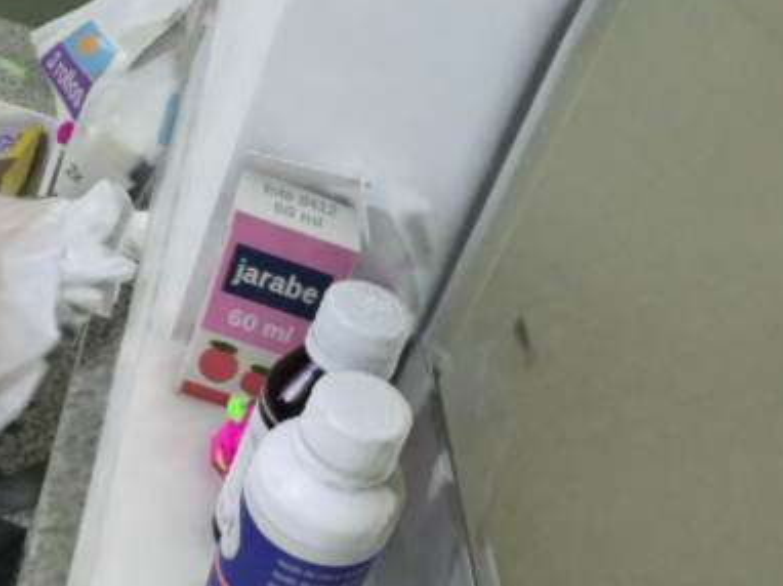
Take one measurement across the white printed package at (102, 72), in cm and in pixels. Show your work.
Real size ~ 11.3 cm
Edges: (39, 62), (182, 86)
Apparent size = sqrt((182 - 39)**2 + (86 - 62)**2) = 145 px
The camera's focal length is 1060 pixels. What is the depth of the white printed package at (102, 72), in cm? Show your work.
Distance from the camera = focal length * real size / apparent size = 1060 * 11.3 / 145 = 82.6 cm
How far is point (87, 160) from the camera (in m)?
0.739
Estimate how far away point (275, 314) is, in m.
0.434
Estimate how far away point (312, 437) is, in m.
0.309
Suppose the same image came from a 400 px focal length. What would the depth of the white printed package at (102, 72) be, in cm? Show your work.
Distance from the camera = focal length * real size / apparent size = 400 * 11.3 / 145 = 31.2 cm
